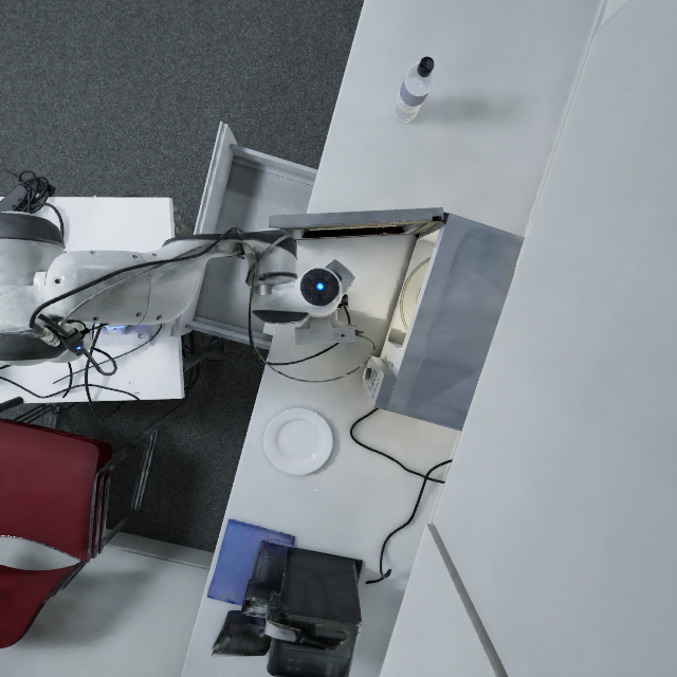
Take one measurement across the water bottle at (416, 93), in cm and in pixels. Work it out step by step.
Physical size ≈ 6.1 cm
Opposite edges: (400, 86), (425, 98)
Size in pixels = √((425 - 400)² + (98 - 86)²) = 28 px
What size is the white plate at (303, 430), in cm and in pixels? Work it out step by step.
Physical size ≈ 18.8 cm
Opposite edges: (274, 417), (321, 465)
Size in pixels = √((321 - 274)² + (465 - 417)²) = 67 px
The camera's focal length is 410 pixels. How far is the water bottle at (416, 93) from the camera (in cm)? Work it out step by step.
Depth = focal length · physical size / size in pixels = 410 · 6.1 / 28 = 89.3 cm
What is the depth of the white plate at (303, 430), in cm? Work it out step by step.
Depth = focal length · physical size / size in pixels = 410 · 18.8 / 67 = 115.0 cm
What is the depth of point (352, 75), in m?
1.040
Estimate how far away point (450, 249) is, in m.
0.856
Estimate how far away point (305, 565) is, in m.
1.125
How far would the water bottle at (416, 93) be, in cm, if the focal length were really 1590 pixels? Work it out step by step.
Depth = focal length · physical size / size in pixels = 1590 · 6.1 / 28 = 346.4 cm
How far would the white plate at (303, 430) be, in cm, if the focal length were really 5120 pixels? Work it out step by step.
Depth = focal length · physical size / size in pixels = 5120 · 18.8 / 67 = 1436.7 cm
